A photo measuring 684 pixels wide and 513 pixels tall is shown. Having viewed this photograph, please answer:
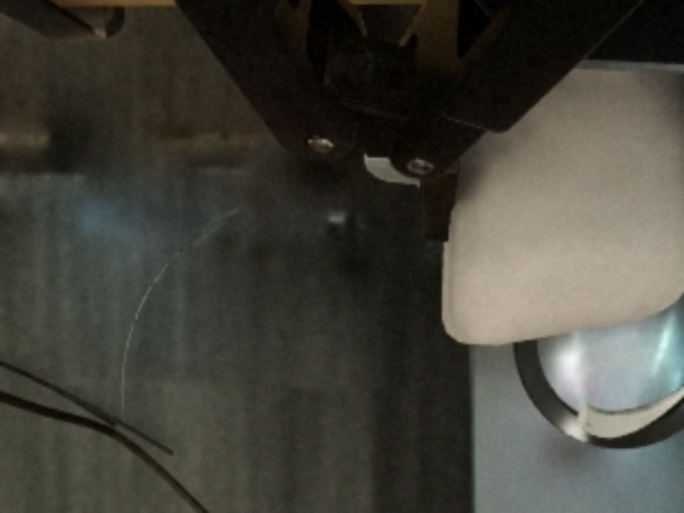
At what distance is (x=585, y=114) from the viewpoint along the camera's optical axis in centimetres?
12.9

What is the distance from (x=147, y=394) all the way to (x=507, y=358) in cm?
96.8

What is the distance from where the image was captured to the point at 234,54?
95mm

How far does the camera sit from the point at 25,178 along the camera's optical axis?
3.927 feet

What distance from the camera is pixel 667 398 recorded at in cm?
23.6

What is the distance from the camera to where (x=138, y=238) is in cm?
117.1

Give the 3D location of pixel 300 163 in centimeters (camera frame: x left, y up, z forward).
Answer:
(6.5, 15.9, 111.7)

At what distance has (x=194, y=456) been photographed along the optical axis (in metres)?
1.182

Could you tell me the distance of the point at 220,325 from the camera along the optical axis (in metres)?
1.158

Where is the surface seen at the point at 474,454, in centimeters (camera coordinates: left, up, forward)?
(-7.6, -11.2, 35.2)

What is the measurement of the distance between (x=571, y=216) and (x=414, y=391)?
40.10 inches

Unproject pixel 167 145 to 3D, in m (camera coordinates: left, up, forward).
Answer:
(0.296, 0.192, 1.152)

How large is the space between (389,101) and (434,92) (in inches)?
0.59

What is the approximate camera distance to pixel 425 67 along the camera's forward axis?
10.9 centimetres

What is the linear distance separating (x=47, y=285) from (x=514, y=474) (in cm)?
105.8

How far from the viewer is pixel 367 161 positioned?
0.428 feet
